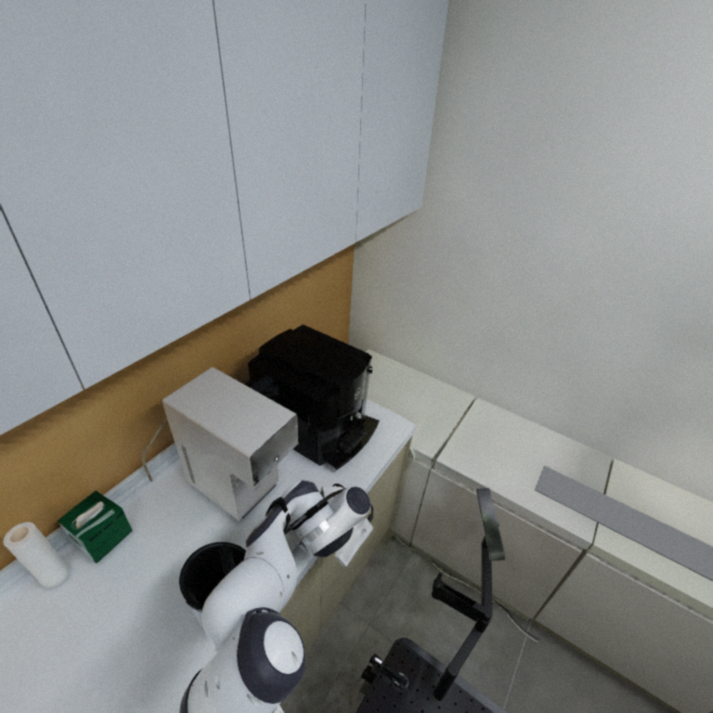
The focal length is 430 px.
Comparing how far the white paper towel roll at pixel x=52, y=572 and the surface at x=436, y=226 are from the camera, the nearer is the white paper towel roll at pixel x=52, y=572.
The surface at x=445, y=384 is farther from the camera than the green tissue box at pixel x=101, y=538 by 0.89m.
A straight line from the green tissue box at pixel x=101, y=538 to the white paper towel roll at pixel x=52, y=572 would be 0.12m long.
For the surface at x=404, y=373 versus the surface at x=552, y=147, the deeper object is the surface at x=404, y=373.
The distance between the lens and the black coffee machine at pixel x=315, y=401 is 1.29m.
